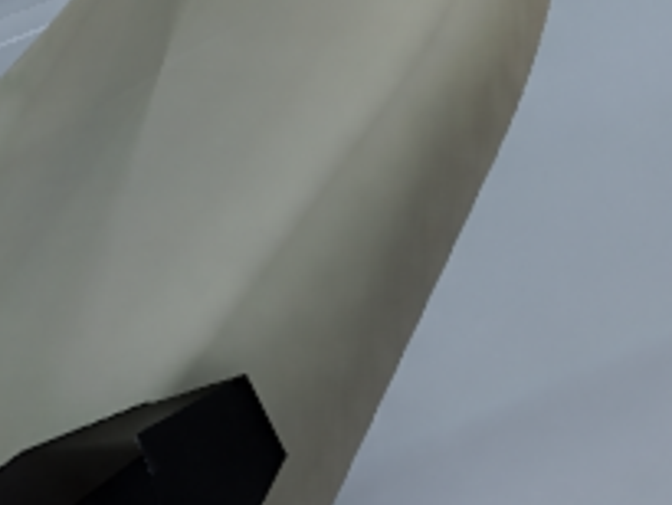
> Which sits further from the lens, the spot at pixel x=339, y=198 or the spot at pixel x=631, y=467?
a. the spot at pixel x=339, y=198
b. the spot at pixel x=631, y=467
b. the spot at pixel x=631, y=467
> The spot at pixel x=598, y=77 — depth?
a. 0.719 m
b. 0.475 m
b. 0.475 m
> how far away is the spot at pixel x=339, y=198 from the spot at pixel x=598, y=77
a. 0.303 m
b. 0.193 m
b. 0.193 m
